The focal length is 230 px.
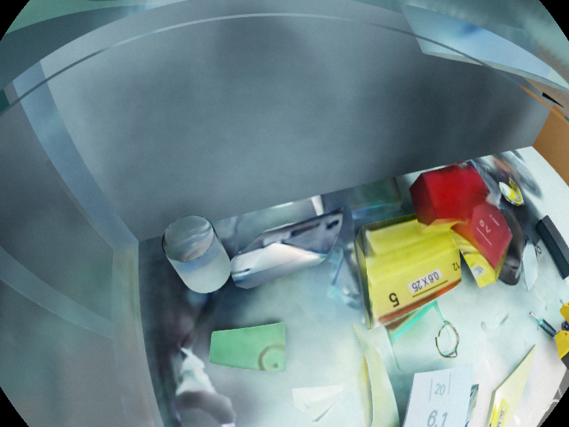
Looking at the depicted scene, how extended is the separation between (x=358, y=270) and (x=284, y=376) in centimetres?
13.4

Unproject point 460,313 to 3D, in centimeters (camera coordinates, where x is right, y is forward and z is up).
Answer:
(20.7, 19.5, -11.7)

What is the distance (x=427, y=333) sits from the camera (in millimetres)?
186

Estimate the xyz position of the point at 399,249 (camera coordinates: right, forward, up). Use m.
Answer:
(0.125, 0.226, -0.040)

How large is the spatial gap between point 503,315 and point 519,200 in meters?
0.28

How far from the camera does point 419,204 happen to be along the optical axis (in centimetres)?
24.4

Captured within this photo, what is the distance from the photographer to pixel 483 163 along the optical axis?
399 mm

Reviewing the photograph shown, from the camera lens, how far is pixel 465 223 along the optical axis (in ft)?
0.70

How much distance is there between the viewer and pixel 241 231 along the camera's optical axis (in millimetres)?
266

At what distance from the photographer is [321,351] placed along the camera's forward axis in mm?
182

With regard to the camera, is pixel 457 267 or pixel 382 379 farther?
pixel 457 267

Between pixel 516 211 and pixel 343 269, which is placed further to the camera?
pixel 516 211

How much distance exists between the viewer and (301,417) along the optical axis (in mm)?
142

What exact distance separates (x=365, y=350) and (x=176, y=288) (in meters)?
0.20

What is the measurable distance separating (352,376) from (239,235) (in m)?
0.19

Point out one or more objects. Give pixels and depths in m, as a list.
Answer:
- red yellow cardboard box (486, 235): 0.204 m
- black rectangular block (543, 224): 0.248 m
- silvery plastic bag (283, 241): 0.202 m
- translucent plastic cup (200, 273): 0.187 m

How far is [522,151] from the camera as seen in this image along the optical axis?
0.50 m

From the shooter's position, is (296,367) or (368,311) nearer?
(296,367)
